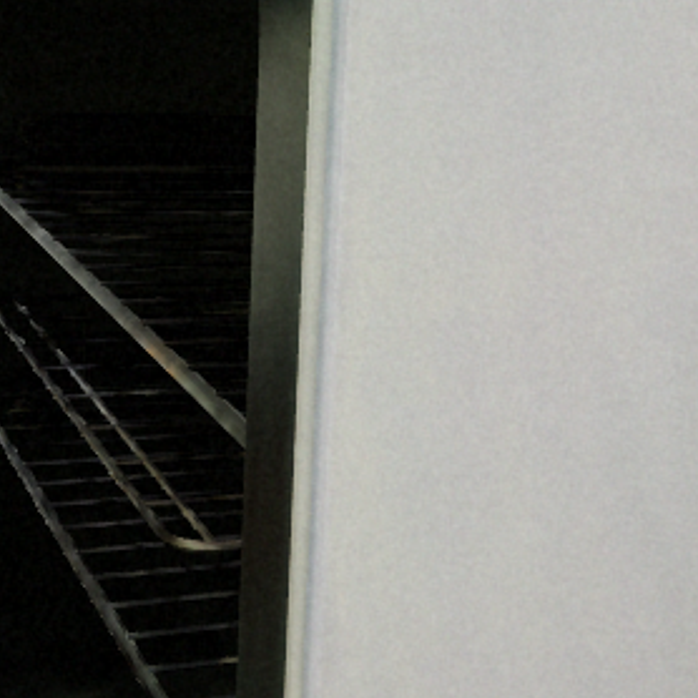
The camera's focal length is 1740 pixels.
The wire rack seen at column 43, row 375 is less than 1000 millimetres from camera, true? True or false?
true
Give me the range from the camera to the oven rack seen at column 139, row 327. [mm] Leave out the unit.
513
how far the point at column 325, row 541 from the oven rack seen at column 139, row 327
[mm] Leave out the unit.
196
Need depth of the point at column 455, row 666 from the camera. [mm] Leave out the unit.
347
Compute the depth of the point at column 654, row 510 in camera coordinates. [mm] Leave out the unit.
354
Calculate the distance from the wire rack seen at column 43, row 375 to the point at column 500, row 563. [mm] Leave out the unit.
359
